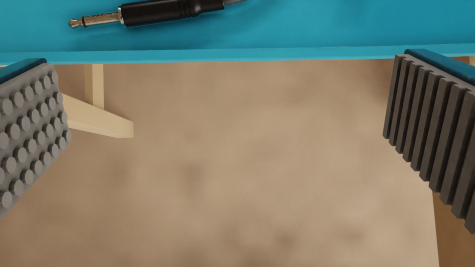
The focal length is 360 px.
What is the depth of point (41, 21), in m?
0.214
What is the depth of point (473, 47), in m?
0.204
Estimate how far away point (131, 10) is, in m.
0.200
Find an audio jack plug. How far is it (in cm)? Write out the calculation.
Position in the image: (88, 23)
Endpoints: (72, 28), (122, 16)
Apparent size = sqrt((122 - 72)**2 + (28 - 16)**2) = 51 px
Physical size ~ 3.0 cm
Distance = focal length * physical size / apparent size = 360 * 3.0 / 51 = 21.2 cm
